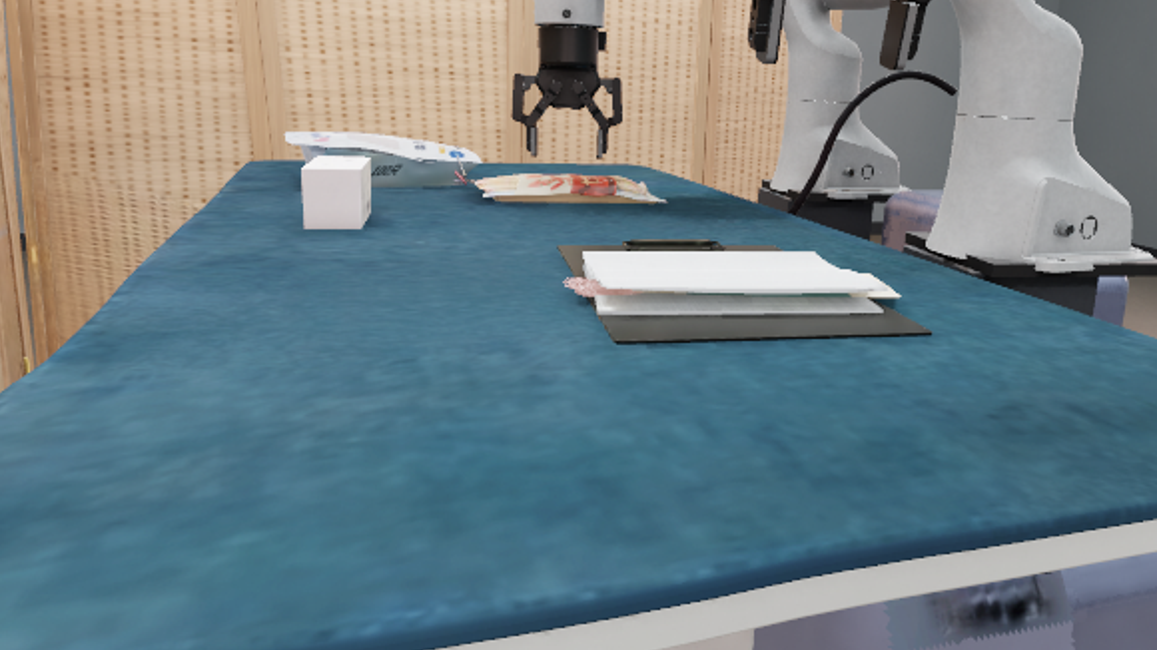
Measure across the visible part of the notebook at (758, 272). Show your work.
True size ~ 21.7 cm
Opposite edges: (584, 272), (855, 272)
Size in pixels = 855 - 584 = 271 px
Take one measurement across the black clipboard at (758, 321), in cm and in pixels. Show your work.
True size ~ 22.7 cm
Opposite edges: (600, 321), (915, 321)
Size in pixels = 915 - 600 = 315 px
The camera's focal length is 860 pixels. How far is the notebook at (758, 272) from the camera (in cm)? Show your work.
Depth = focal length * true size / size in pixels = 860 * 21.7 / 271 = 68.9 cm
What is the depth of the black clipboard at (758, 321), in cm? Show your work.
Depth = focal length * true size / size in pixels = 860 * 22.7 / 315 = 62.0 cm
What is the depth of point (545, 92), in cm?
109.2
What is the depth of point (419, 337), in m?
0.542
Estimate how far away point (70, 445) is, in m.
0.371
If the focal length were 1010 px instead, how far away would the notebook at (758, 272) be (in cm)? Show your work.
Depth = focal length * true size / size in pixels = 1010 * 21.7 / 271 = 80.9 cm
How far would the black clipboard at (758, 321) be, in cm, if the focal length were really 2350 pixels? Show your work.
Depth = focal length * true size / size in pixels = 2350 * 22.7 / 315 = 169.3 cm
